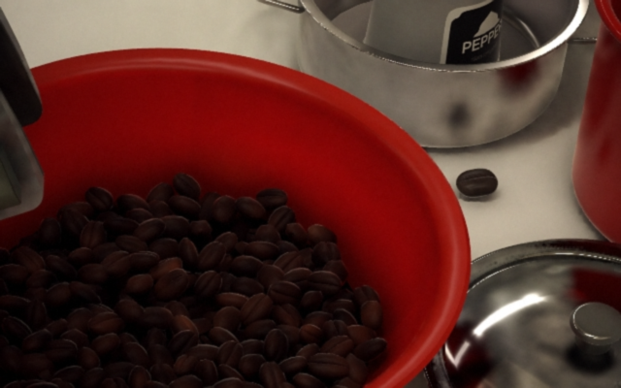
The depth at the spot at <115, 72> is 74.3 cm.
The real-world distance between the spot at <423, 62> and the spot at <115, 72> is approximately 10.1 cm.
Taking depth into account, the spot at <607, 357> and the spot at <127, 377> are 13.3 cm apart.
The estimated distance from the spot at <604, 322> to the spot at <273, 177> is 11.7 cm.
